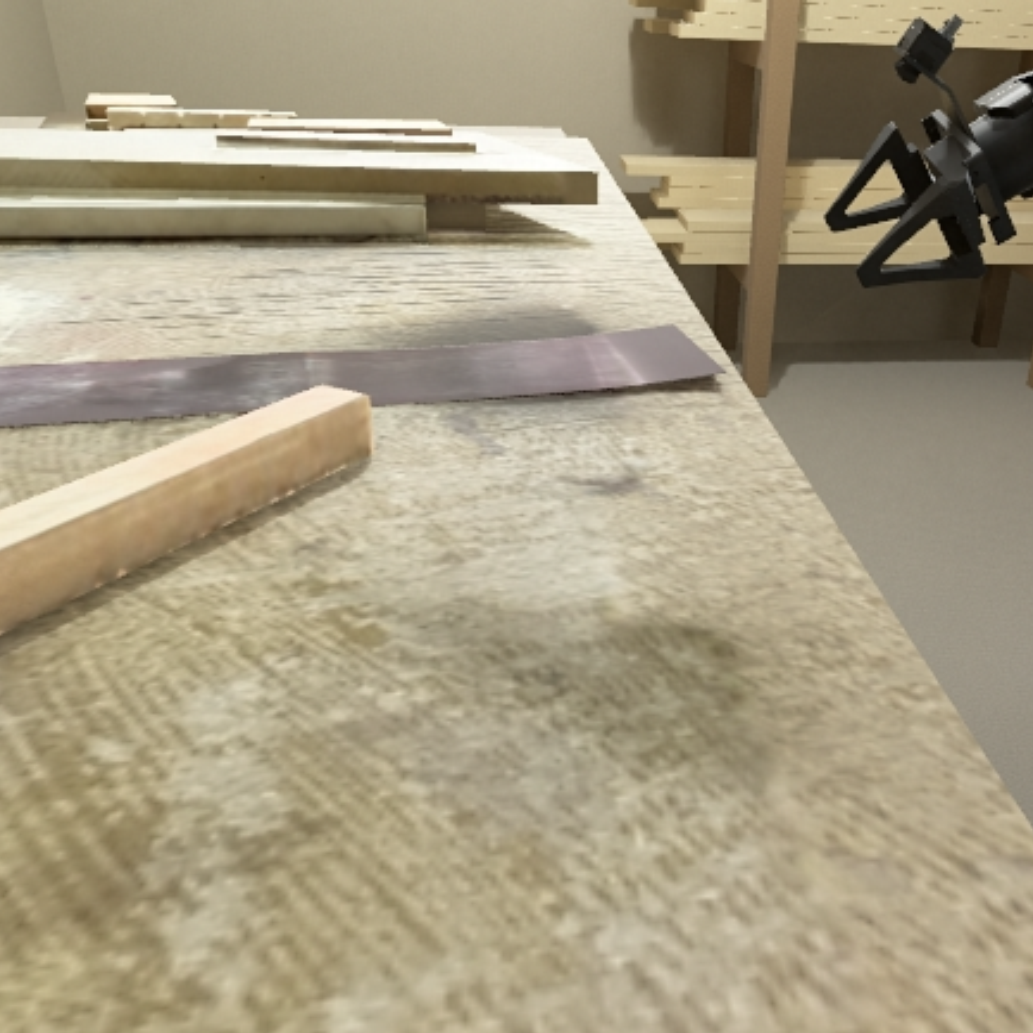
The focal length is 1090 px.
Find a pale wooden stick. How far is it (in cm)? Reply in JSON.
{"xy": [3, 591], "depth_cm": 33.7}
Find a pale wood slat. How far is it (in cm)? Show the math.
Location: (227, 136)
Edges: (217, 138), (475, 143)
Size in pixels = sqrt((475 - 217)**2 + (143 - 138)**2) = 258 px
True size ~ 19.6 cm
Depth = focal length * true size / size in pixels = 1090 * 19.6 / 258 = 82.8 cm
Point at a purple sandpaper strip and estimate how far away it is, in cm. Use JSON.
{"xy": [622, 355], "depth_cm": 59.4}
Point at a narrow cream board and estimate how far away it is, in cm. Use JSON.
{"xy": [146, 213], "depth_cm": 77.4}
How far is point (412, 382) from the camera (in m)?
0.56
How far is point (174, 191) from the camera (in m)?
0.80
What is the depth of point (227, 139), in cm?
83.8
